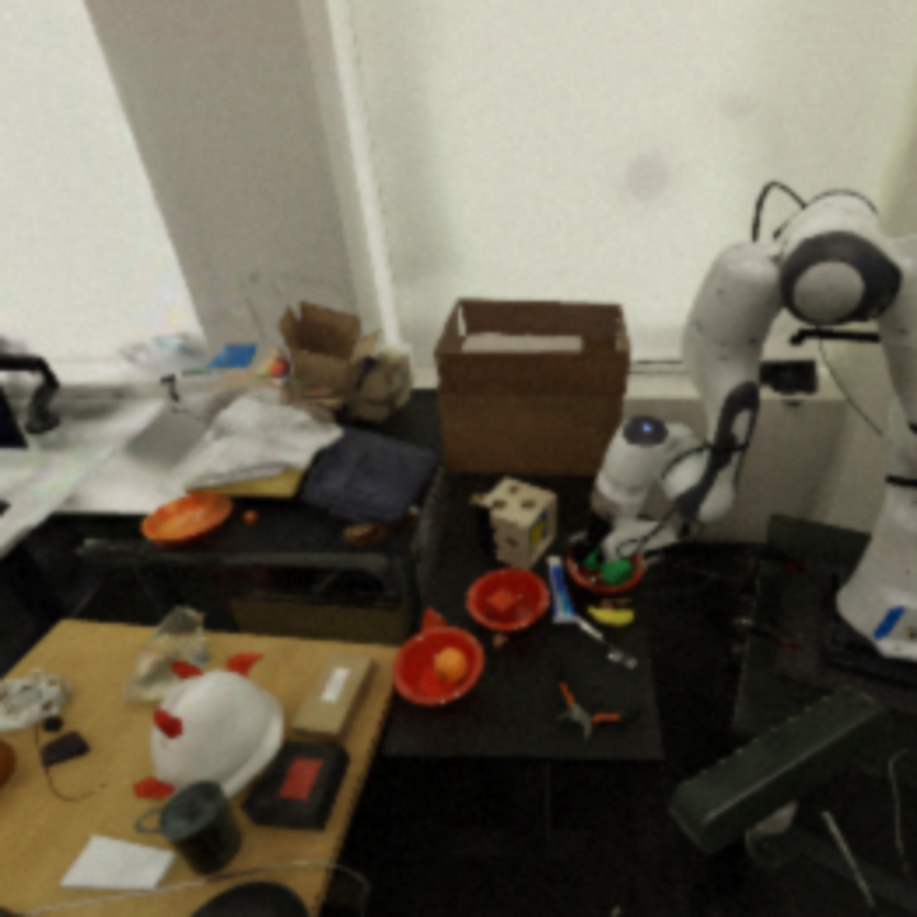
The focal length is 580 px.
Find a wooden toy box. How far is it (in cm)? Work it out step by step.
Position in the image: (533, 530)
Edges: (503, 559), (528, 485)
Size in the image = sqrt((528 - 503)^2 + (559 - 485)^2) = 78 px
Physical size ≈ 18.7 cm
Depth = focal length * physical size / size in the image = 580 * 18.7 / 78 = 139.1 cm
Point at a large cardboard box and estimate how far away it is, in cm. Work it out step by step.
Position in the image: (561, 400)
Edges: (438, 384), (626, 390)
Size in the image = sqrt((626 - 438)^2 + (390 - 384)^2) = 188 px
Physical size ≈ 49.8 cm
Depth = focal length * physical size / size in the image = 580 * 49.8 / 188 = 153.6 cm
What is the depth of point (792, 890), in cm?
148.0
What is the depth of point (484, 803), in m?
1.66
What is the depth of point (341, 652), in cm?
118.0
